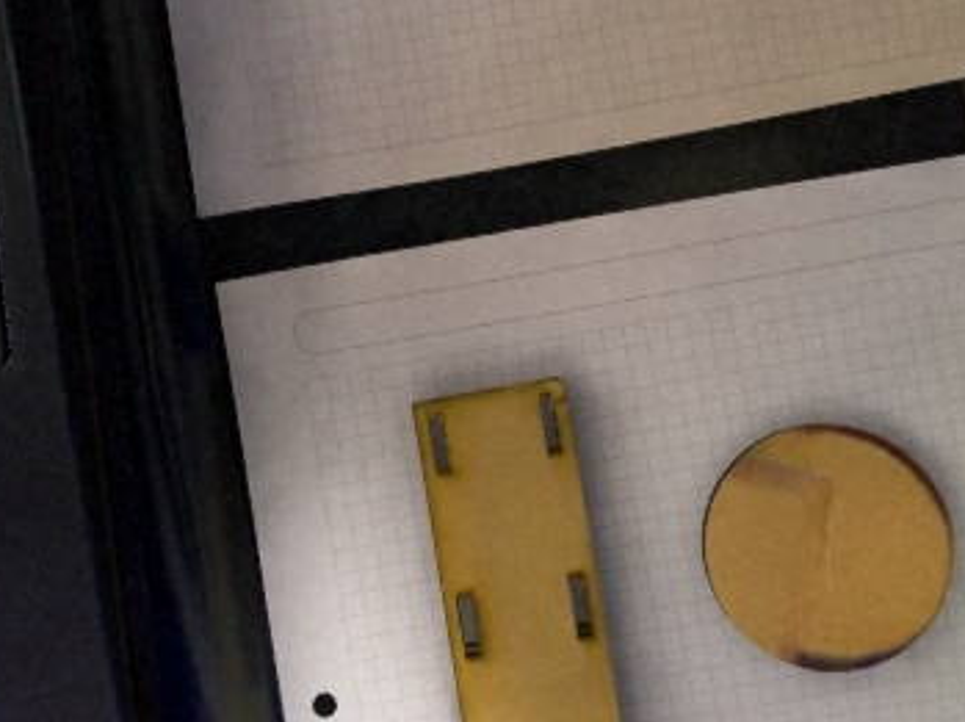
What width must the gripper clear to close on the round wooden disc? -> 5.7 centimeters
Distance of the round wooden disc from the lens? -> 15.0 centimeters
